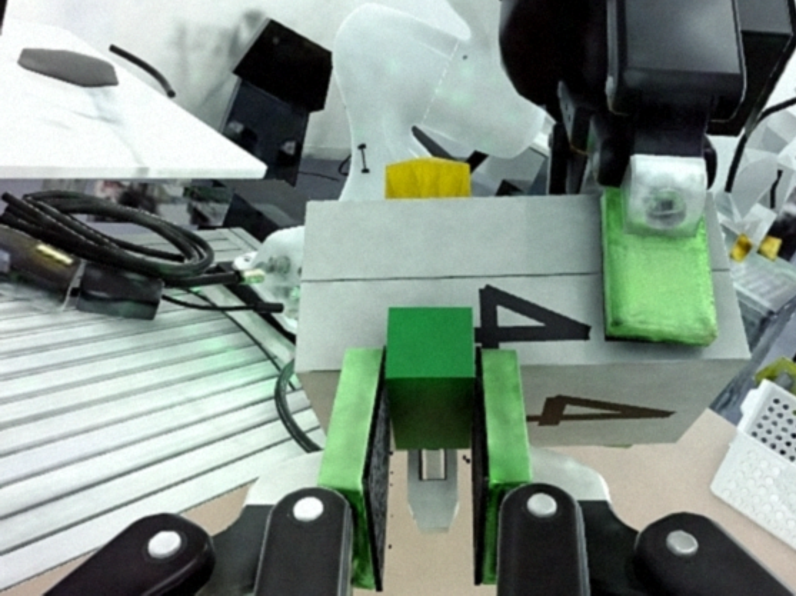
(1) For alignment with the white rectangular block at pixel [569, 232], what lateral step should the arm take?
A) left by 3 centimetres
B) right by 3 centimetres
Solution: B
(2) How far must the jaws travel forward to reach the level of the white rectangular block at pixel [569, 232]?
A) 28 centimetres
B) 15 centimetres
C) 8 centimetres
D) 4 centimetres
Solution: D
